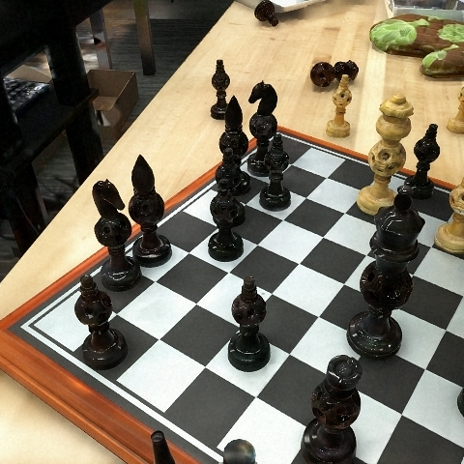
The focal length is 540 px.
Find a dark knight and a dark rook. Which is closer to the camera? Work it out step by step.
Dark knight: pixel (105, 230), depth ~ 37.8 cm
Dark rook: pixel (333, 391), depth ~ 26.4 cm
Depths: 26.4 < 37.8
Answer: dark rook
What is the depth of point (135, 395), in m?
0.33
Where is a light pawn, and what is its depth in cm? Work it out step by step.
Location: (339, 95)
Edge pixels: (336, 138), (347, 75)
Size in the image = sqrt((347 - 336)**2 + (138 - 75)**2) = 64 px
Real size ~ 7.0 cm
Distance = focal length * real size / size in the image = 540 * 7.0 / 64 = 59.1 cm
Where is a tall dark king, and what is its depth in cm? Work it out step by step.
Location: (390, 264)
Edge pixels: (365, 267), (410, 277)
Size in the image = sqrt((410 - 365)**2 + (277 - 267)**2) = 46 px
Real size ~ 2.7 cm
Distance = focal length * real size / size in the image = 540 * 2.7 / 46 = 31.7 cm
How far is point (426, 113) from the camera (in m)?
0.67
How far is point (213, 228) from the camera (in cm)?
46.0
